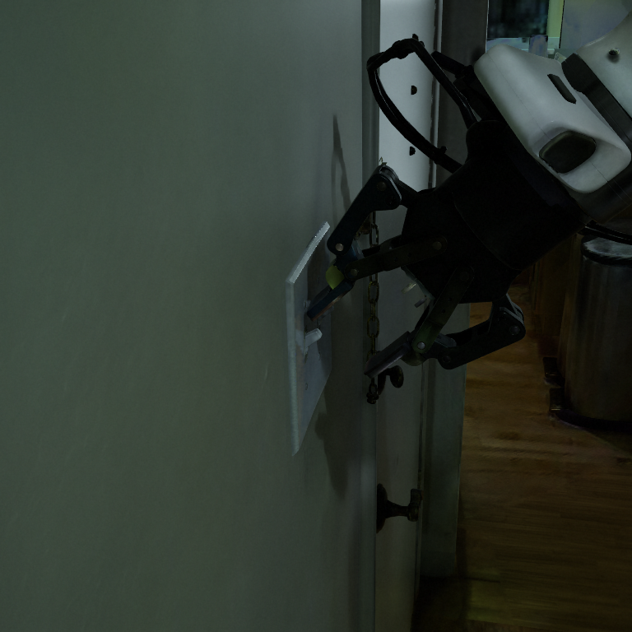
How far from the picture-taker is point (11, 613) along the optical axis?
0.21 meters

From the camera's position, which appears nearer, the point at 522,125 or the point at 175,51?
the point at 175,51

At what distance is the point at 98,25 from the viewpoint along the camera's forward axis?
9.44 inches

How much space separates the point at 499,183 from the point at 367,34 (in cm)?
32.8

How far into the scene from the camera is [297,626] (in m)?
0.60

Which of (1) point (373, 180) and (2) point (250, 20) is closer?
(2) point (250, 20)

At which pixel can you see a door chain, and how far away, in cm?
[374,305], 80.5 cm

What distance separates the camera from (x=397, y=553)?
59.67 inches

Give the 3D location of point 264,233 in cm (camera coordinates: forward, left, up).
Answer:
(44.2, 2.8, 4.5)

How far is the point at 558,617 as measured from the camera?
2.14 meters

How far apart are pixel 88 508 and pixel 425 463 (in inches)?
77.28

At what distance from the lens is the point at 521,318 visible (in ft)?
1.71

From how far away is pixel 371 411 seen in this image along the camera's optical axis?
2.890 ft

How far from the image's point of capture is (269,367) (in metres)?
0.47

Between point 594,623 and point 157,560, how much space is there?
2.09m

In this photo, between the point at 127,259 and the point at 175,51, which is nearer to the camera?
the point at 127,259

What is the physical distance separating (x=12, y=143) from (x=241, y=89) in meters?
0.20

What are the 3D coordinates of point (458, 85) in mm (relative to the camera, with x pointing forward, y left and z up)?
(549, -96, 154)
